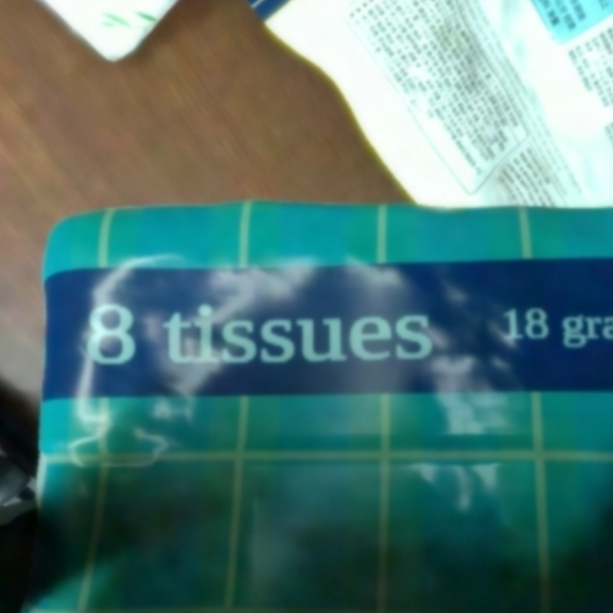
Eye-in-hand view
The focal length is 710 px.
**Need depth of the small tissue pack @ x=548, y=428 from the camera. Reply in plain English.**
The scene depth at the small tissue pack @ x=548, y=428 is 64 millimetres.

**How much larger is the depth of the point at x=481, y=83 than that of the point at x=409, y=406? Reply in plain English.**
With the point at x=409, y=406 set to zero depth, the point at x=481, y=83 sits at 187 millimetres.

**Depth check: which is nearer the camera, the point at x=349, y=148 or the point at x=508, y=569? Reply in plain English.**
Of the point at x=349, y=148 and the point at x=508, y=569, the shallower in depth is the point at x=508, y=569.

